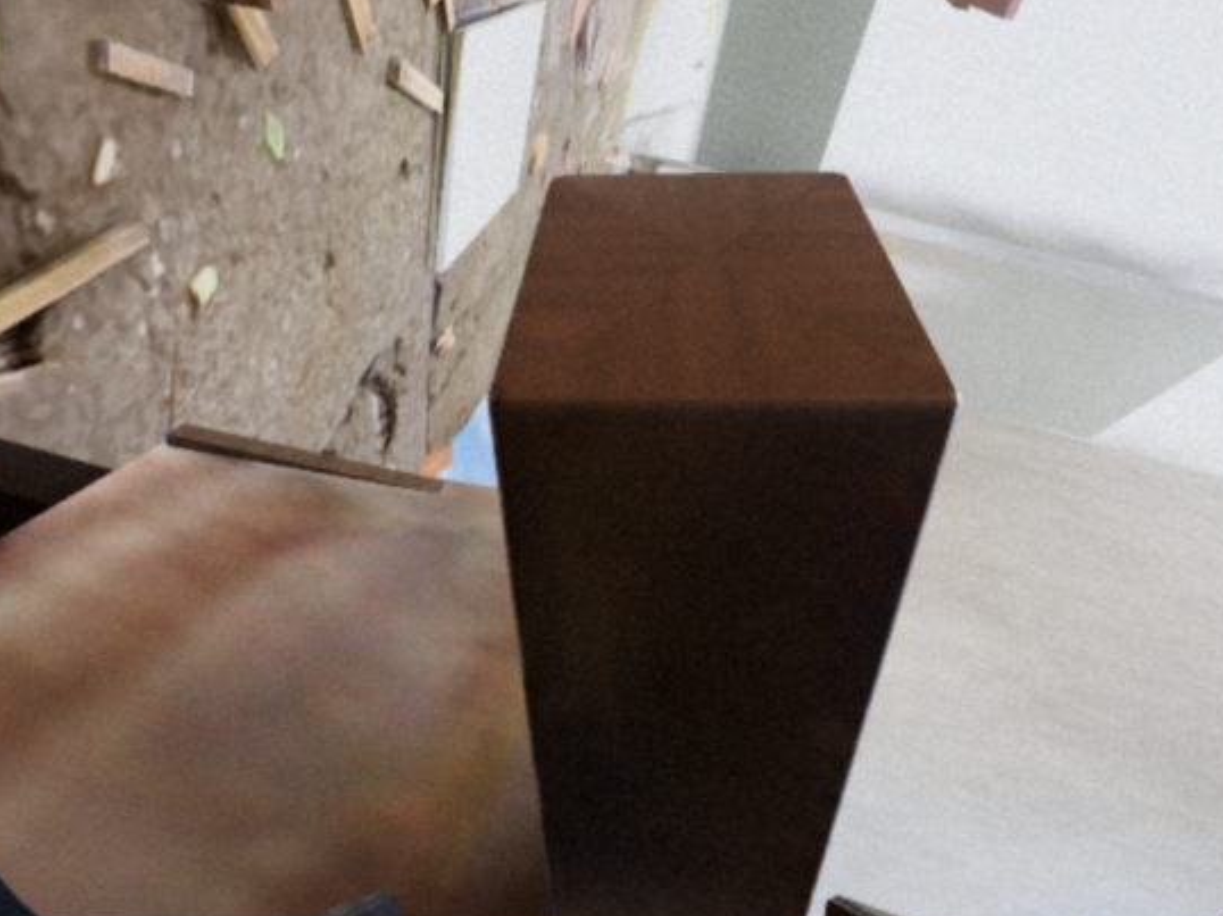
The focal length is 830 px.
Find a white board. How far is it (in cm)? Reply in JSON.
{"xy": [508, 60], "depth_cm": 104.2}
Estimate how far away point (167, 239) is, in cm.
49.7
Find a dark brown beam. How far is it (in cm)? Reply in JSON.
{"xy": [721, 357], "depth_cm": 7.3}
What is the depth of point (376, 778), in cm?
20.2
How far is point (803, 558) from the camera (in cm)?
8.0
